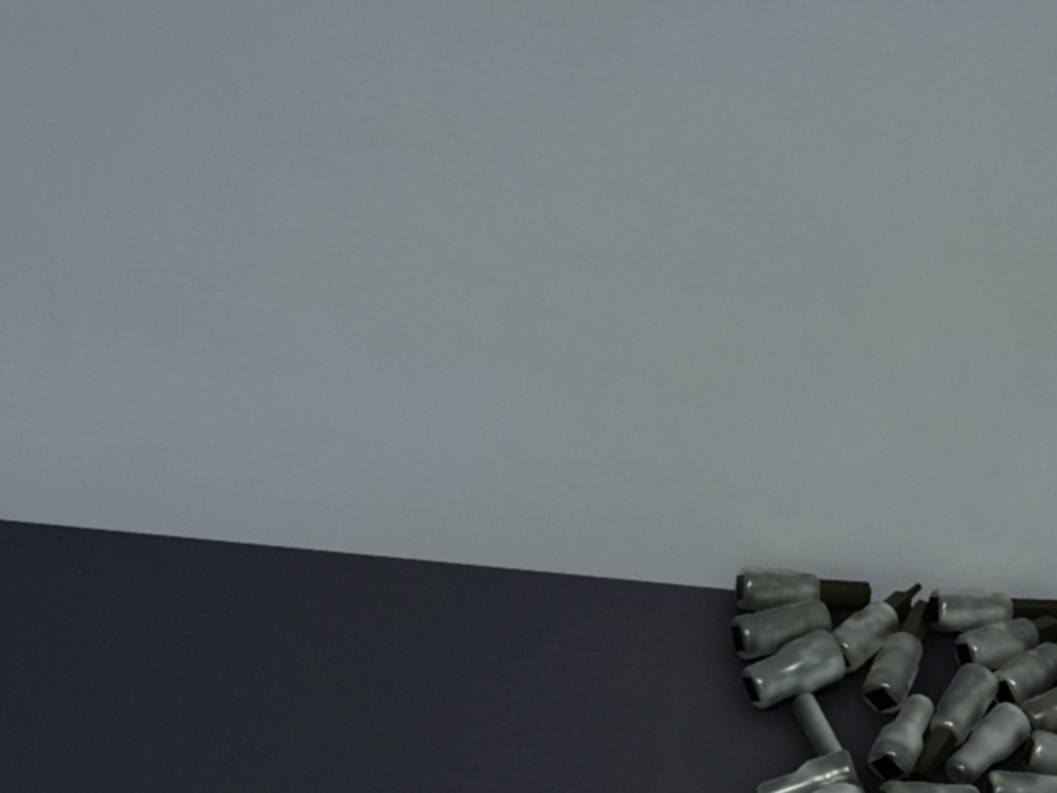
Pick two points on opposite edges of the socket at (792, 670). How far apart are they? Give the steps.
True size ~ 2.6 cm
Edges: (745, 691), (840, 649)
Apparent size = sqrt((840 - 745)**2 + (691 - 649)**2) = 104 px
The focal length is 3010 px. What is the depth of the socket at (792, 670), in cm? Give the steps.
Distance = focal length * true size / apparent size = 3010 * 2.6 / 104 = 75.2 cm
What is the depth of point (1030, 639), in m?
0.760
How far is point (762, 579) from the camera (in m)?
0.757
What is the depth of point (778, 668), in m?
0.738
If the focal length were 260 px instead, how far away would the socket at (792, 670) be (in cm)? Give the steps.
Distance = focal length * true size / apparent size = 260 * 2.6 / 104 = 6.5 cm
